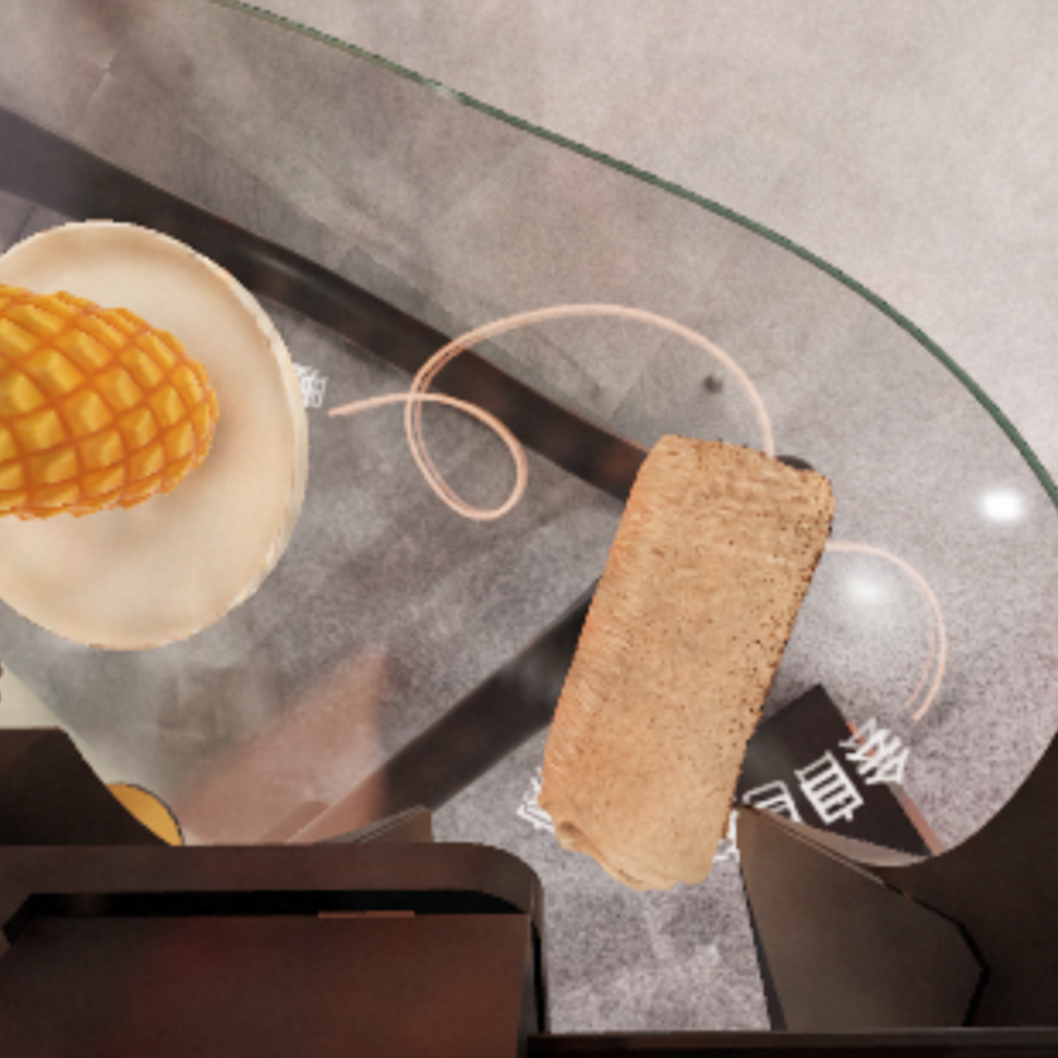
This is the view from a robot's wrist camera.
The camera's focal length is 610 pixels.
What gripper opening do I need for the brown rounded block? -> 0.077 metres
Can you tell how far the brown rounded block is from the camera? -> 0.239 metres
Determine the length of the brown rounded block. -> 0.168 metres
